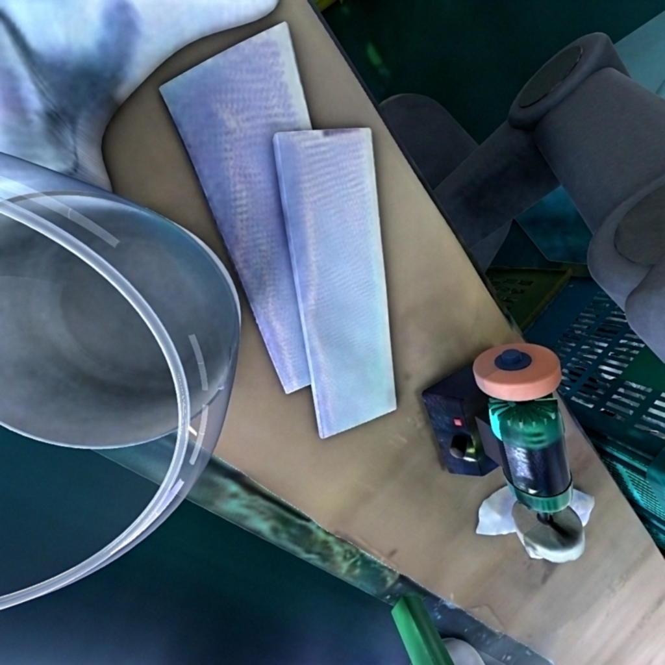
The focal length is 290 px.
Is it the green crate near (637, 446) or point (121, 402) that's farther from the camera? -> The green crate near (637, 446) is more distant.
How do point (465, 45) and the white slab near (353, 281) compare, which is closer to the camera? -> The white slab near (353, 281) is in front.
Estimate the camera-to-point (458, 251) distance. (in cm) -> 34.2 centimetres.
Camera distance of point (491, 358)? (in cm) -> It's about 30.0 centimetres away.
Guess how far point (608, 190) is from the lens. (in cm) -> Around 33.6 centimetres.
